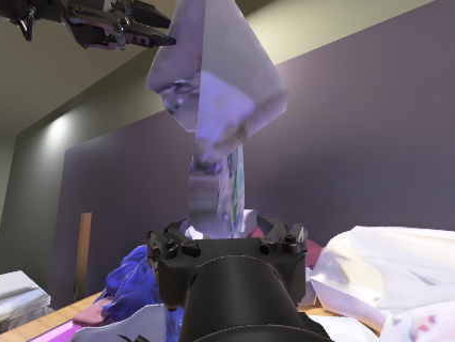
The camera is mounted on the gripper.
How far do the fingertips need to slide left or right to match up with the point at x=113, y=327?
Answer: Approximately 19 cm to the left.
How much should the hand move up or down, in its own frame, to line up with the point at x=113, y=327?
Answer: Should be 23 cm down.
How far is the point at x=113, y=327 in front of your fingers, counting only the gripper's forward direction?
Answer: That'd be 9 cm.
Tell me the sideways offset of the point at x=437, y=293 relative to the end effector.
Answer: Should be 39 cm to the right.
Please estimate how far the point at x=437, y=293 lies ahead of the gripper tips along its pointing axis.
Answer: Looks like 9 cm.
